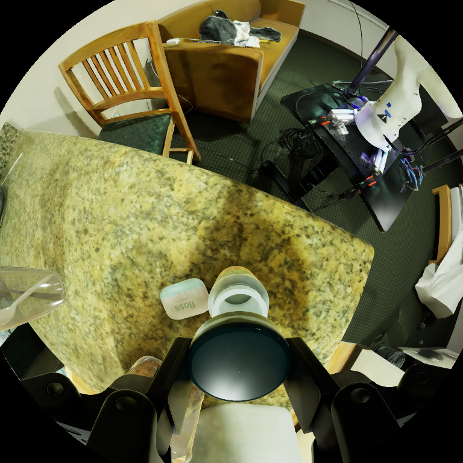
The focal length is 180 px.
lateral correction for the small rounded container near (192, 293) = left
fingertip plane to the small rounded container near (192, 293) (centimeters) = 13
